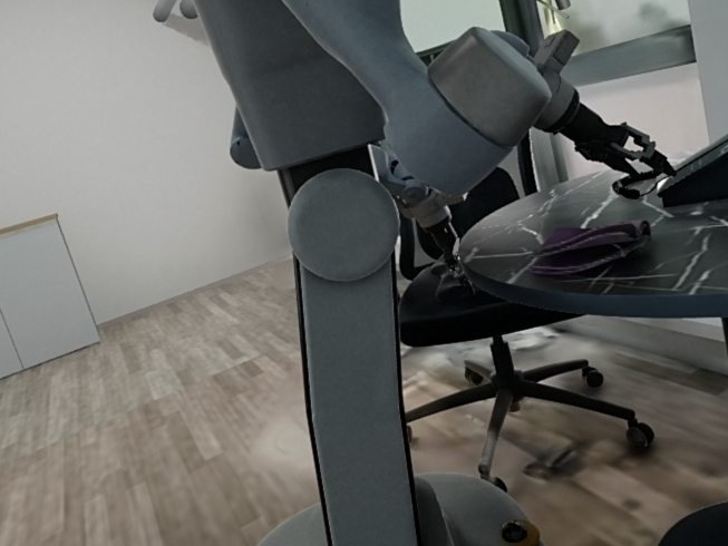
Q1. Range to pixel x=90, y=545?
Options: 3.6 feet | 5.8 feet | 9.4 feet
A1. 5.8 feet

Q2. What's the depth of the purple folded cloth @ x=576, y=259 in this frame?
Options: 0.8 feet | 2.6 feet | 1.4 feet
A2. 2.6 feet

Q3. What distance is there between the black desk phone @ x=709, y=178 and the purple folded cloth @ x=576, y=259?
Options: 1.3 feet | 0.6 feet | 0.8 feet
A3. 0.8 feet

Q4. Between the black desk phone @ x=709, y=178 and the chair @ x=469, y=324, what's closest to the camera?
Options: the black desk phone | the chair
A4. the black desk phone

